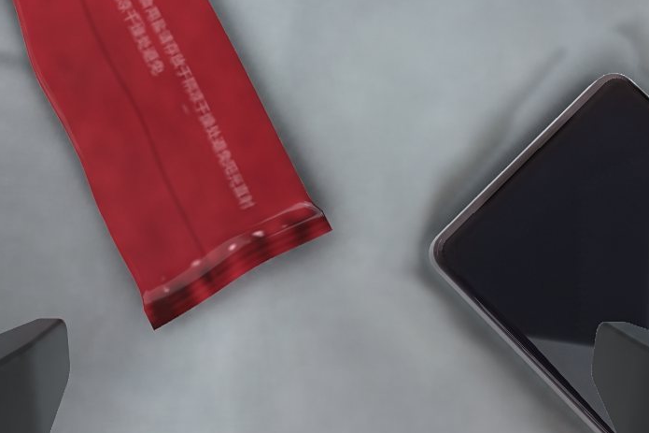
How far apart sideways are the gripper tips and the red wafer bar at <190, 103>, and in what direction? It's 3.4 cm left.
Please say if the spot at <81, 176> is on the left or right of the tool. left
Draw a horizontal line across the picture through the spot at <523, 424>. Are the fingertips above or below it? In the picture, the fingertips are above the spot at <523, 424>.
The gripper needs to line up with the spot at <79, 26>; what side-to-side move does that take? Close to 6.5 cm left.
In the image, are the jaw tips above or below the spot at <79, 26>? In the image, the jaw tips are below the spot at <79, 26>.
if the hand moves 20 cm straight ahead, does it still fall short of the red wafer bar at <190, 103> nope
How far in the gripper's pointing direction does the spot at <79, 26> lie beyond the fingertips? Approximately 9.1 cm.
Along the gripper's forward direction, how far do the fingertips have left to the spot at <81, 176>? Still 8.1 cm.
